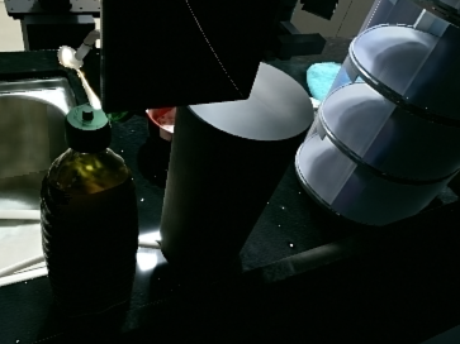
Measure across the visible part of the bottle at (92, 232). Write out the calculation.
Actual size ~ 8.8 cm
Edge pixels: (40, 232), (139, 232)
Size in the image = 139 - 40 = 99 px
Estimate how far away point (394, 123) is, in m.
0.51
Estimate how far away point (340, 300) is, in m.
0.56
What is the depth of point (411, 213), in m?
0.64
